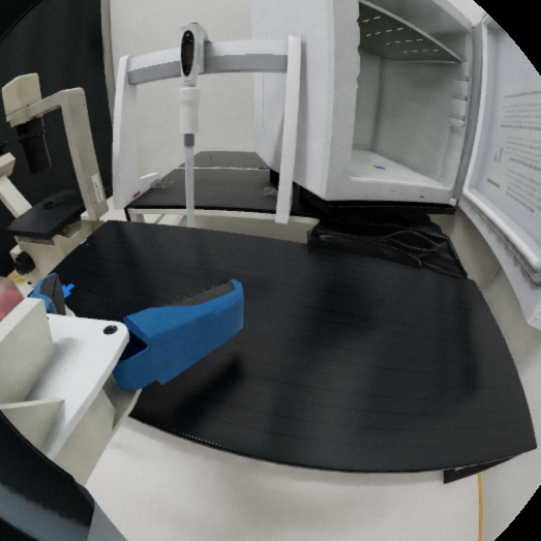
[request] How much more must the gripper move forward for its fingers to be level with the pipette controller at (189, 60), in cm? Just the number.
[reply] 16.9
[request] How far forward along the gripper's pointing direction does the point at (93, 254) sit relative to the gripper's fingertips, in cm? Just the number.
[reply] 9.1
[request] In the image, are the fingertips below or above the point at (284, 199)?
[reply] below
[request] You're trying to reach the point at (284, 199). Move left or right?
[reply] right
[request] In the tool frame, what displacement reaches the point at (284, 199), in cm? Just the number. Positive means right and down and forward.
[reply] [13.0, -2.9, 16.6]
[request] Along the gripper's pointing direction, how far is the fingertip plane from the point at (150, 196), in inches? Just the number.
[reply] 10.6
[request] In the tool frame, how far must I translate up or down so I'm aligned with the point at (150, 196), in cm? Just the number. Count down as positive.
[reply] -1.6
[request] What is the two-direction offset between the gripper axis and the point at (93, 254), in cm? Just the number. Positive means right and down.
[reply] [-11.0, 2.1]
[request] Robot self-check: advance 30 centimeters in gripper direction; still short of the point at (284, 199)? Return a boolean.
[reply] false
